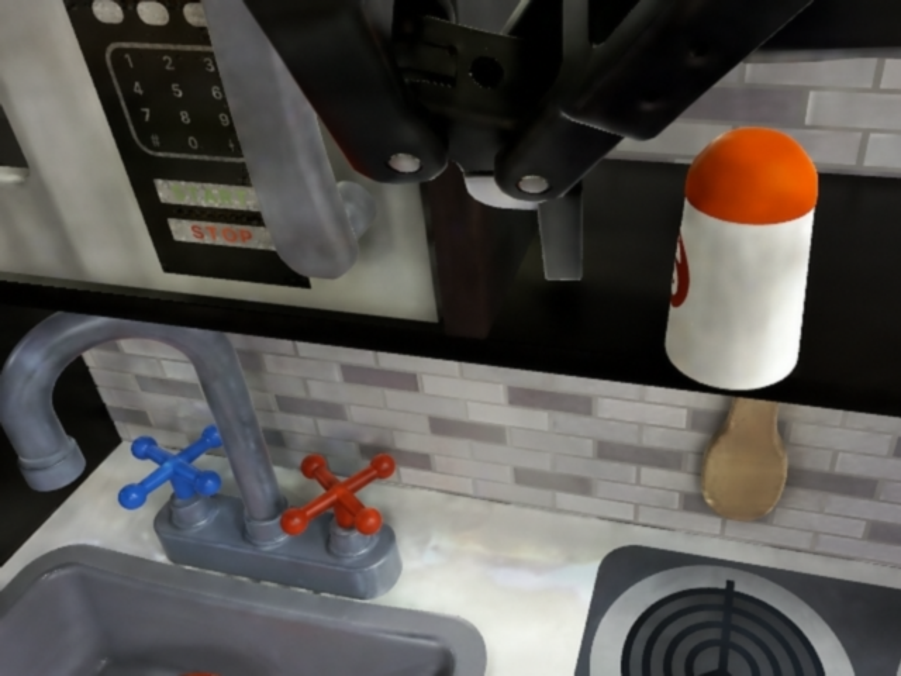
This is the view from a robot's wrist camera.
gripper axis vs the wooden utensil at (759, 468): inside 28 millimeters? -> no
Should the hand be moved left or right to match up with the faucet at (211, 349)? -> left
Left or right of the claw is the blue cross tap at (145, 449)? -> left
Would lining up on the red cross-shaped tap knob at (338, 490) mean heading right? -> no
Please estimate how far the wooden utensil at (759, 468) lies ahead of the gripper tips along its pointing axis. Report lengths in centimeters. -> 22.1 centimeters
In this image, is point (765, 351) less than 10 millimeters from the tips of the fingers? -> no
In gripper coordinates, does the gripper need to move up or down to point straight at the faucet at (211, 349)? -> up
